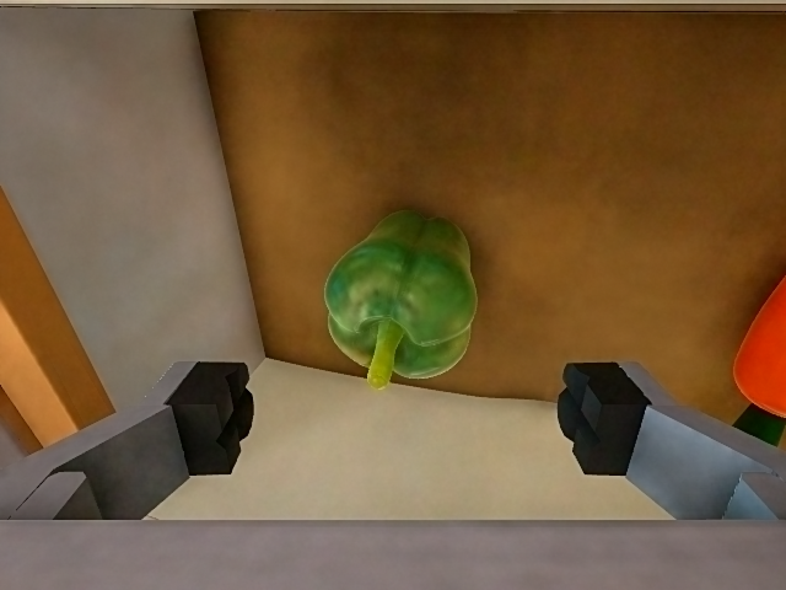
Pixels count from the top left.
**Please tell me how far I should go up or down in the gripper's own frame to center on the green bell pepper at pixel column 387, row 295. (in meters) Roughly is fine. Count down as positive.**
-0.01

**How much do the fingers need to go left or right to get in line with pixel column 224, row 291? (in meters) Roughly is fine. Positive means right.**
-0.07

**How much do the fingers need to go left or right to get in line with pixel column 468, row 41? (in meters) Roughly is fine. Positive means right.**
+0.02

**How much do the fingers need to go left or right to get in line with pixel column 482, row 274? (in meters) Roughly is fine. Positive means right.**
+0.03

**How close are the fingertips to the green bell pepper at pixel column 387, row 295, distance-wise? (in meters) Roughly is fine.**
0.03

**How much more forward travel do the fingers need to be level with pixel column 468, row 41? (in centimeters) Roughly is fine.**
6

